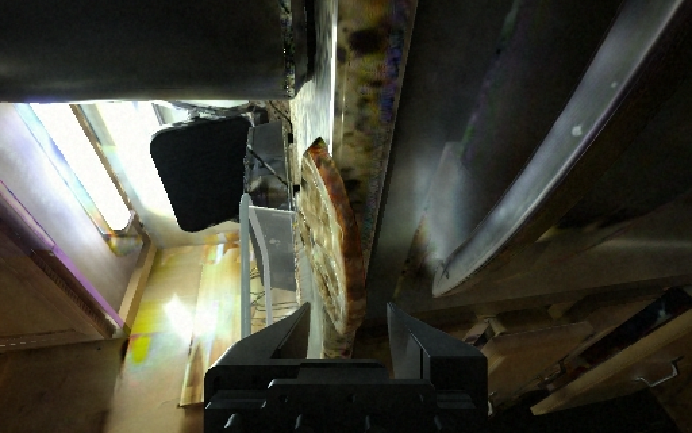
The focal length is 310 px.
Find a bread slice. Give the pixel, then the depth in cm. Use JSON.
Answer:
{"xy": [327, 232], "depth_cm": 16.6}

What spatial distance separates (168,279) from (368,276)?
3.037 feet

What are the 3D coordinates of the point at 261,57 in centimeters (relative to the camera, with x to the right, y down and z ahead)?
(-3.9, -7.4, 14.6)

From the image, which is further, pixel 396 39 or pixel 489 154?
pixel 489 154

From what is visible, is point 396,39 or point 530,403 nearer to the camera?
point 396,39

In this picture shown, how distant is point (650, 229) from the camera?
0.296 m

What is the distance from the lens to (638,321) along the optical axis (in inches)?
23.90

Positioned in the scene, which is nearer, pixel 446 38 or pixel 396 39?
pixel 396 39

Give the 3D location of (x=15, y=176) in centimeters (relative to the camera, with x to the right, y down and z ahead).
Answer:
(-58.6, -7.1, 55.7)

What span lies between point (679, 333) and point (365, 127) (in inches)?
23.70

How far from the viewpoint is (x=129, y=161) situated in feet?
2.707

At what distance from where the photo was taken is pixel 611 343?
2.183 ft

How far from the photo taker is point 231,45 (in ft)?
0.459

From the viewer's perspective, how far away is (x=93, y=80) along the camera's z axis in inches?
5.59

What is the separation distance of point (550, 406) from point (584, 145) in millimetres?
813

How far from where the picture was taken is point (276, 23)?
0.138 m

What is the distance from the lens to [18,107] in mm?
575

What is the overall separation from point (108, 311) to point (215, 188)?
393mm
